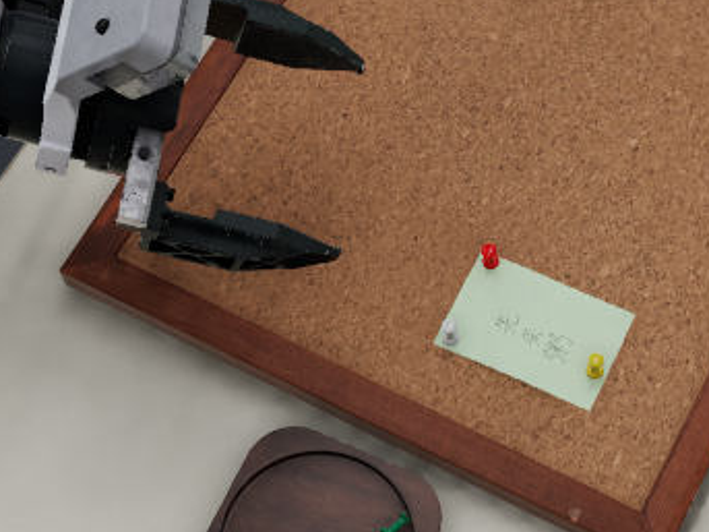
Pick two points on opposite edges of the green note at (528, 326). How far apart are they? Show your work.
Actual size ≈ 7.5 cm
Opposite edges: (458, 296), (611, 362)
Size in pixels = √((611 - 458)² + (362 - 296)²) = 167 px
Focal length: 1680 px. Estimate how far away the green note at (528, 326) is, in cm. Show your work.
Distance from the camera = focal length · actual size / size in pixels = 1680 · 7.5 / 167 = 75.4 cm
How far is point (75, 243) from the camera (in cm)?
77.6
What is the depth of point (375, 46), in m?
0.803
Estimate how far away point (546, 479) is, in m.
0.722
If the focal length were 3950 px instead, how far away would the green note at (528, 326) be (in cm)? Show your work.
Distance from the camera = focal length · actual size / size in pixels = 3950 · 7.5 / 167 = 177.4 cm
